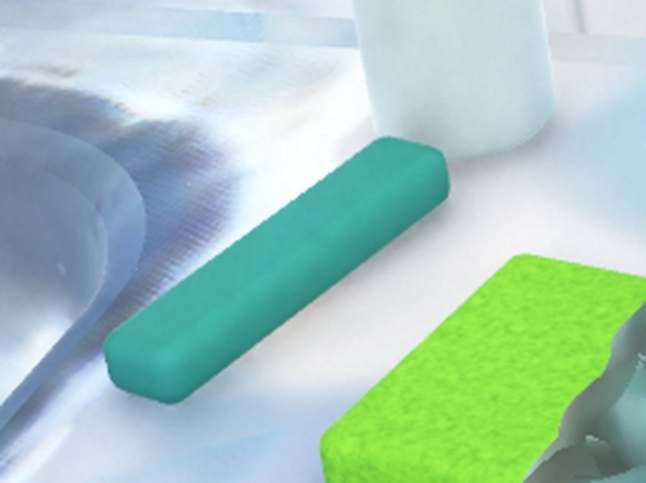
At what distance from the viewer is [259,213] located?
44.00 inches

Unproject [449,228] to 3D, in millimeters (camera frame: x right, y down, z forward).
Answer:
(40, -4, 1089)

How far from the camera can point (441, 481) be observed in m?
0.927

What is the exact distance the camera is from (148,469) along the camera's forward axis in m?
0.997

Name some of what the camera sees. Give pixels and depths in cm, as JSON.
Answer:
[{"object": "dish soap bottle", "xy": [481, 11], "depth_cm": 109.4}]

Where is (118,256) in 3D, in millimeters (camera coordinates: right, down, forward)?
(-66, 5, 1112)

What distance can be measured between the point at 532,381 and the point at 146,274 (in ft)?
0.601

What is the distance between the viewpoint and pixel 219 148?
1161 mm

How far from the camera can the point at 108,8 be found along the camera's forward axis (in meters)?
1.260

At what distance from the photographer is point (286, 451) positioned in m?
0.993

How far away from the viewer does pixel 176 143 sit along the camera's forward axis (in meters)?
1.170

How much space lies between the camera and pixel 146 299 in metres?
1.082

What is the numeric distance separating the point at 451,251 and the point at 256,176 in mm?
93

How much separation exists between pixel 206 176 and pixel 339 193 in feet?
0.266

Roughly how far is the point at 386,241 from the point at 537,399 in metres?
0.145
